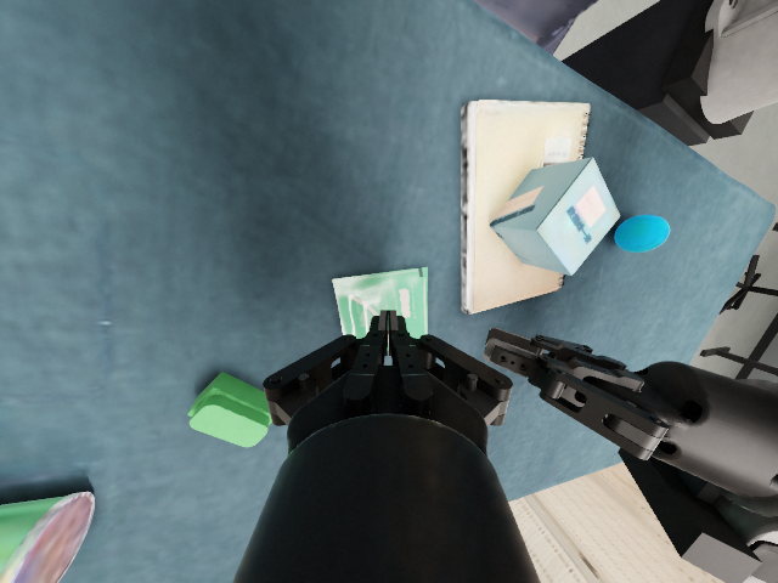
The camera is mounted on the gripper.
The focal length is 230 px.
displacement to the spot at pixel (558, 279), fingertip origin, gripper axes
Report lengths in m.
Head 0.231 meters right, 0.000 meters up and 0.122 meters forward.

Looking at this frame, how far are the fingertips from the cream spiral notebook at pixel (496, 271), in m?
0.156 meters in a straight line.

Work out how far left or right the blue ball is from the claw. Report lengths in m.
That's 0.330 meters right.

